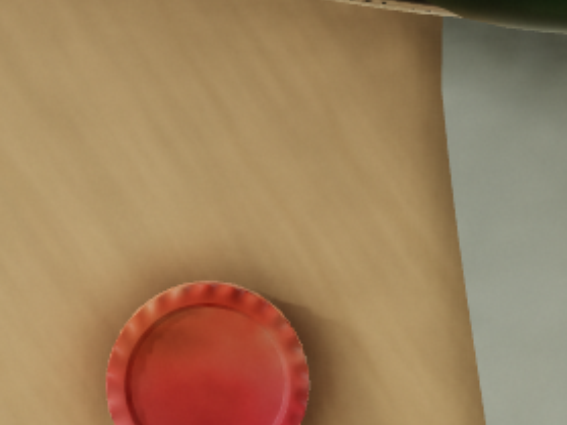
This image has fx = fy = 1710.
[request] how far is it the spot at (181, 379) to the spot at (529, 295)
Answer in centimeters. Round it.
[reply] 6
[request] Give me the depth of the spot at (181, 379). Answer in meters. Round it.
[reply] 0.27
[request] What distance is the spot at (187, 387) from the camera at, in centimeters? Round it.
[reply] 27
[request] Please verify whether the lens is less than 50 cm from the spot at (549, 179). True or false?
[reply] true
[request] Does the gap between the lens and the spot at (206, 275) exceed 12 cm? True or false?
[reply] true
